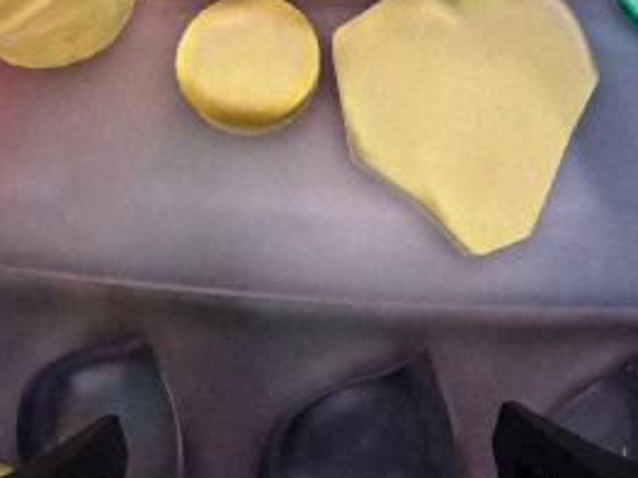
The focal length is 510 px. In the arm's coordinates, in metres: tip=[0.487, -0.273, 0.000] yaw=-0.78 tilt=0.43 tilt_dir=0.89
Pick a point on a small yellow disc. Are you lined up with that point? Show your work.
Small yellow disc: pixel (236, 54)
Spot straight below the gripper: (313, 378)
Offset right in the image ≈ -0.028 m
Offset up in the image ≈ 0.119 m
Image right, in the arm's axes = (cos(yaw), sin(yaw)) = (cos(-0.78), sin(-0.78)) = (0.711, -0.703)
Image up, in the arm's axes = (-sin(yaw), cos(yaw)) = (0.703, 0.711)
Move = offset right × image right + offset up × image up = -0.028 × (0.711, -0.703) + 0.119 × (0.703, 0.711) = (0.064, 0.104) m
Target = tip + move = (0.487, -0.273) + (0.064, 0.104) = (0.551, -0.169) m
Length of the move = √(0.064² + 0.104²) = 0.122 m
Lined up (within 0.02 m)? 0.122 ≥ 0.02, so no
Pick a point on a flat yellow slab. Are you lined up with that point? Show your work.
Flat yellow slab: pixel (457, 117)
Spot straight below the gripper: (313, 378)
Offset right in the image ≈ 0.056 m
Offset up in the image ≈ 0.092 m
Image right, in the arm's axes = (cos(yaw), sin(yaw)) = (cos(-0.78), sin(-0.78)) = (0.711, -0.703)
Image up, in the arm's axes = (-sin(yaw), cos(yaw)) = (0.703, 0.711)
Move = offset right × image right + offset up × image up = 0.056 × (0.711, -0.703) + 0.092 × (0.703, 0.711) = (0.104, 0.026) m
Target = tip + move = (0.487, -0.273) + (0.104, 0.026) = (0.591, -0.247) m
Length of the move = √(0.104² + 0.026²) = 0.107 m
Lined up (within 0.02 m)? 0.107 ≥ 0.02, so no
